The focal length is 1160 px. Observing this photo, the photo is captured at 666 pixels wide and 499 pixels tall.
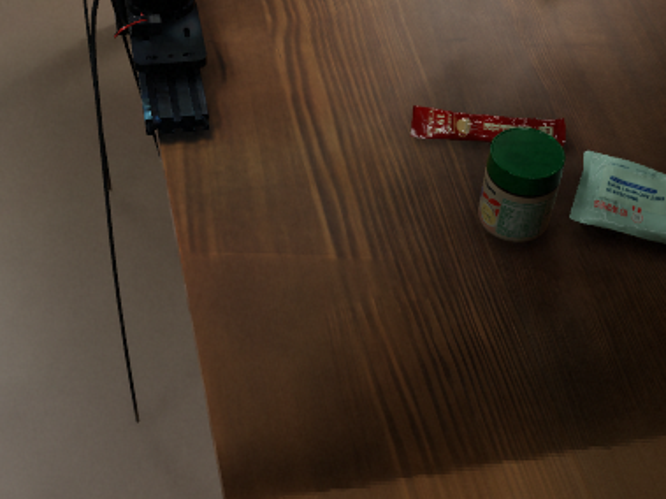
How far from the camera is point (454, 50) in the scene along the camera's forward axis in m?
1.235

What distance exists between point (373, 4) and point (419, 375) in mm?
506

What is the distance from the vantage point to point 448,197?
1.083m

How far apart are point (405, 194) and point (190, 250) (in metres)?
0.208

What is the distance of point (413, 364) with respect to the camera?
95.1 centimetres

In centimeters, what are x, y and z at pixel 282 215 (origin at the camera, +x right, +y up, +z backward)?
(-4.6, 3.1, -105.7)

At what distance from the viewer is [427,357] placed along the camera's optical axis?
95.6cm

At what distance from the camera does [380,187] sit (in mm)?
1088

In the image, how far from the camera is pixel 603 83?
3.971ft

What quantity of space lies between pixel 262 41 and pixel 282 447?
0.501 metres

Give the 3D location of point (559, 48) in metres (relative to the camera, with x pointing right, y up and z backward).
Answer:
(0.247, 0.219, -1.247)

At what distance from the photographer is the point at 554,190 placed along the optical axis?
100.8 cm

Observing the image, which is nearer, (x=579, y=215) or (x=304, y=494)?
(x=304, y=494)

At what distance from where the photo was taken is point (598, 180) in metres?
1.062

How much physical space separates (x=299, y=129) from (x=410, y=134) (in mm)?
109

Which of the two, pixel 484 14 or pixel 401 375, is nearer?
pixel 401 375

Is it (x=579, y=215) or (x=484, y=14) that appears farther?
(x=484, y=14)
